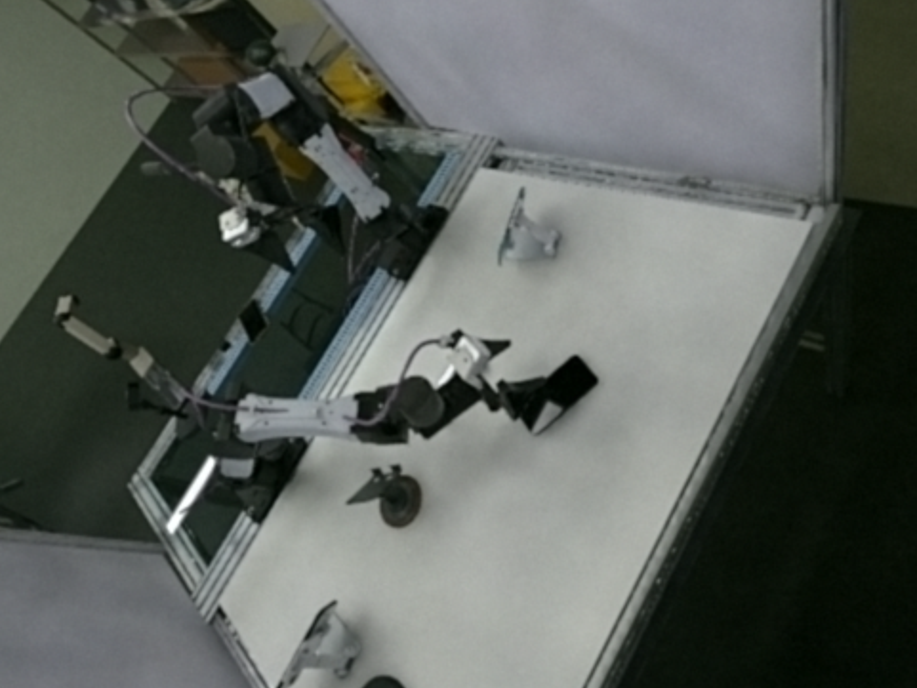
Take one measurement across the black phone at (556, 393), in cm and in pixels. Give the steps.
True size ≈ 14.8 cm
Opposite edges: (523, 422), (588, 366)
Size in pixels = √((588 - 523)² + (422 - 366)²) = 86 px
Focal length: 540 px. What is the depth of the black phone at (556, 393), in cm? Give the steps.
Distance from the camera = focal length × true size / size in pixels = 540 × 14.8 / 86 = 92.9 cm
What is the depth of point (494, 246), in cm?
114.8
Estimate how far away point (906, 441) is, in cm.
140.5
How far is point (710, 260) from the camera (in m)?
0.89
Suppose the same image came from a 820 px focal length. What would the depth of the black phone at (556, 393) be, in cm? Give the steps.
Distance from the camera = focal length × true size / size in pixels = 820 × 14.8 / 86 = 141.1 cm
